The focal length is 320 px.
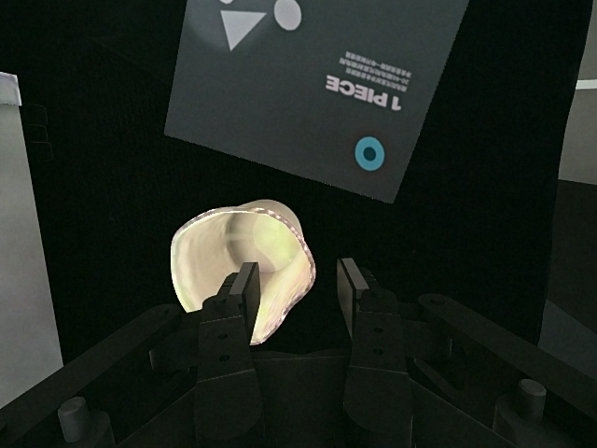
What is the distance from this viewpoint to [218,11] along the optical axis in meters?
0.126

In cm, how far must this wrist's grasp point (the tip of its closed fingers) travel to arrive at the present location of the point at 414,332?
6.1

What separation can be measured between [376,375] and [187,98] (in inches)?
5.02

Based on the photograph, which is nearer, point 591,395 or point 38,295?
point 591,395

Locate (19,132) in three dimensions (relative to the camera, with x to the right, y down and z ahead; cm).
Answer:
(-16.2, -5.3, 18.3)

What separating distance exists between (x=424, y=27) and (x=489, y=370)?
118mm

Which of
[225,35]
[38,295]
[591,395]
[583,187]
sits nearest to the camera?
[591,395]

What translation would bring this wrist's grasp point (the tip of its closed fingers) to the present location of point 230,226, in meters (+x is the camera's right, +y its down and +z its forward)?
(-0.050, -0.027, 0.079)

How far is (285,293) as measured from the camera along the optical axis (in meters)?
0.180

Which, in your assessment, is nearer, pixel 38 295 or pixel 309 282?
pixel 309 282

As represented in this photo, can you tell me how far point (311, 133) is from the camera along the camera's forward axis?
0.436 ft

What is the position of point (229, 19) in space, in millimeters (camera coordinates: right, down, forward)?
(-28, -82, 126)

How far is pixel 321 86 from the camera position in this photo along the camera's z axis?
128 millimetres

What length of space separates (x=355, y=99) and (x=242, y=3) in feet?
0.190

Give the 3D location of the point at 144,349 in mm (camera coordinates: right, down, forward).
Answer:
(-44, 36, 90)

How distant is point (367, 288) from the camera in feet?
0.383

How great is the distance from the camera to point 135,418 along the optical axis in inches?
3.48

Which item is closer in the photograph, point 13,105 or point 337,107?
point 337,107

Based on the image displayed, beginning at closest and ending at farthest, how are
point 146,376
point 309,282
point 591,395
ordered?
1. point 591,395
2. point 146,376
3. point 309,282

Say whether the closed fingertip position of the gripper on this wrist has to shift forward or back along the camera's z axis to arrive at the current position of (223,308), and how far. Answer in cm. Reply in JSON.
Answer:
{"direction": "back", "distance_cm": 4.6}

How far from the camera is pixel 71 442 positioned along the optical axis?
2.66 inches

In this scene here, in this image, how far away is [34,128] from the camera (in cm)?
21.3

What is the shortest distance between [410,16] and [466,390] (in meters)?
0.129

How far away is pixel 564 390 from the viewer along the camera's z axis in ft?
0.220

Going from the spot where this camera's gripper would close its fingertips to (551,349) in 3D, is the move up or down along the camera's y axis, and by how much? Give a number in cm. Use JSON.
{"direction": "down", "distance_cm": 29.8}

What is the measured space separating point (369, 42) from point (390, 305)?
0.325 ft
